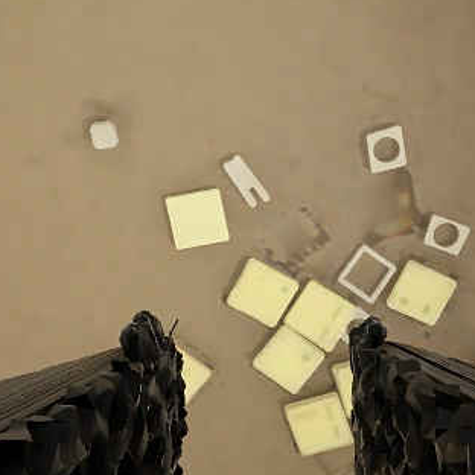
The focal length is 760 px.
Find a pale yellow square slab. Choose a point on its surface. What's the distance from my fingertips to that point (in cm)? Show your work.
Where the fingertips would meet: pixel (264, 393), depth ~ 8.6 cm
Pale yellow square slab: pixel (192, 212), depth ~ 19.3 cm
Ahead = object depth - fingertip depth = 19.3 - 8.6 = 10.7 cm
Right of the fingertips ~ -1.8 cm
Down from the fingertips ~ -0.8 cm
Straight-line distance = sqrt(ahead**2 + right**2 + down**2) = sqrt(10.7**2 + (-1.8)**2 + (-0.8)**2) = 10.9 cm
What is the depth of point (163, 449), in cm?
7.5
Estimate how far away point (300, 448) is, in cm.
20.7
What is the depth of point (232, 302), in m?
0.198
